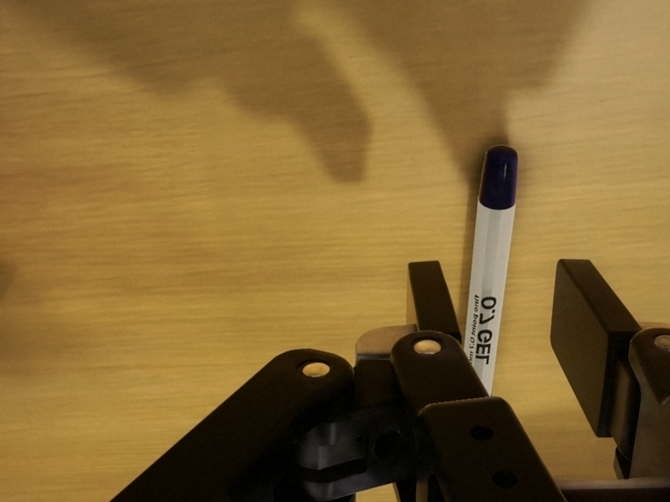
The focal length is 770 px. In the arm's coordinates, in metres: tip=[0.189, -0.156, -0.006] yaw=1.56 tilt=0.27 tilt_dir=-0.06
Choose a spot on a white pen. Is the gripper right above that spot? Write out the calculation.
White pen: at (498, 217)
Going straight down, the gripper lands at: (472, 197)
Gap right in the image ≈ 0.006 m
Gap up in the image ≈ 0.000 m
Image right, in the arm's axes = (cos(yaw), sin(yaw)) = (cos(1.56), sin(1.56)) = (0.011, 1.000)
Image up, in the arm's axes = (-sin(yaw), cos(yaw)) = (-1.000, 0.011)
Move = gap right × image right + gap up × image up = 0.006 × (0.011, 1.000) + 0.000 × (-1.000, 0.011) = (0.000, 0.006) m
Goal = tip + move = (0.189, -0.156) + (0.000, 0.006) = (0.189, -0.150) m
Distance to move = √(0.000² + 0.006²) = 0.006 m
Lined up (within 0.02 m)? 0.006 < 0.02, so yes
